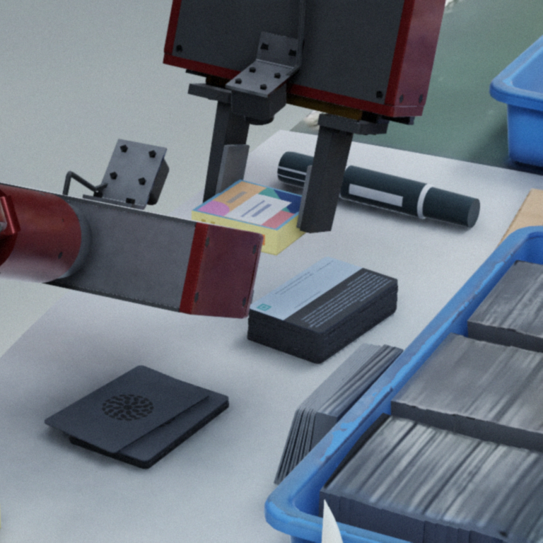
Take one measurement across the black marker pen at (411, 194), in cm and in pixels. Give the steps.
True size ≈ 2.3 cm
Opposite edges: (406, 214), (415, 180)
Size in pixels = √((415 - 406)² + (214 - 180)²) = 35 px
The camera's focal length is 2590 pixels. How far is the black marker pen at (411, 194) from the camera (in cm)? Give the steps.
Depth = focal length × true size / size in pixels = 2590 × 2.3 / 35 = 170.2 cm
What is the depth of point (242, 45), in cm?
147.3
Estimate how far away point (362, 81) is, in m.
1.439
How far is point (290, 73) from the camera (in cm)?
145.0
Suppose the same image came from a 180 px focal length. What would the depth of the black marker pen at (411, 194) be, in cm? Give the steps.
Depth = focal length × true size / size in pixels = 180 × 2.3 / 35 = 11.8 cm
